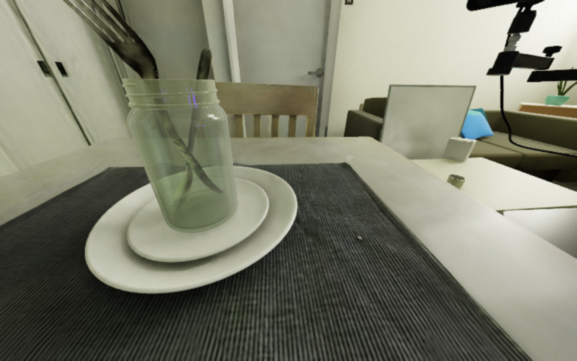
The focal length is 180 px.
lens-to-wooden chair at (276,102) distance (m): 0.63
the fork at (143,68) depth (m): 0.12
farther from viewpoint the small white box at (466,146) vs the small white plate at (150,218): small white box
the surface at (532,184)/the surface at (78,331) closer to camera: surface at (78,331)
